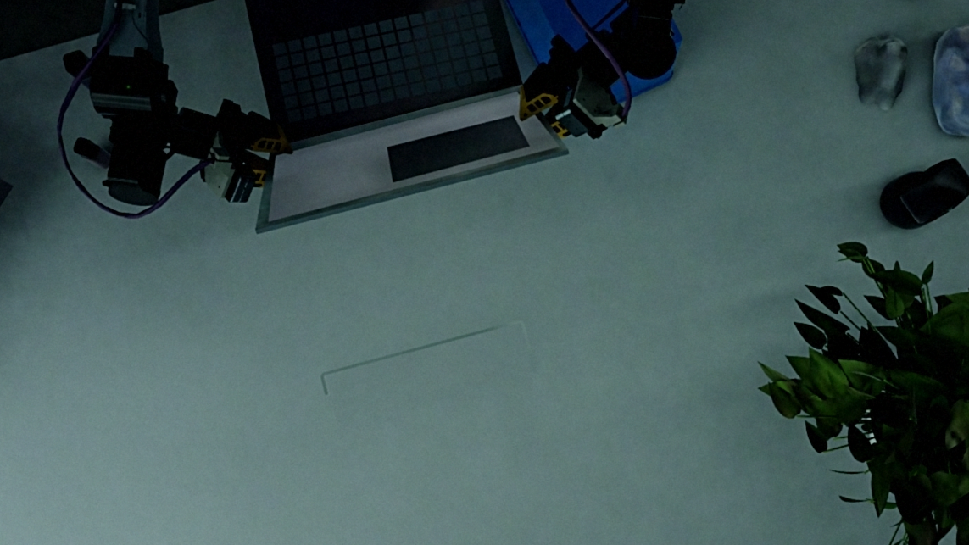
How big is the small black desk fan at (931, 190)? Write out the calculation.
Real size ≈ 14.0 cm
Edges: (883, 215), (967, 173)
Size in pixels = sqrt((967 - 883)^2 + (215 - 173)^2) = 94 px
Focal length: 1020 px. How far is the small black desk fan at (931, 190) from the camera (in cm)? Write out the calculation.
Depth = focal length * real size / size in pixels = 1020 * 14.0 / 94 = 151.9 cm
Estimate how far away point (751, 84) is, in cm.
153.3
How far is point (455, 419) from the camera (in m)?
1.461
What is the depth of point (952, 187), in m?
1.372
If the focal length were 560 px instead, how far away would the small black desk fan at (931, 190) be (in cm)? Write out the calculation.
Depth = focal length * real size / size in pixels = 560 * 14.0 / 94 = 83.4 cm
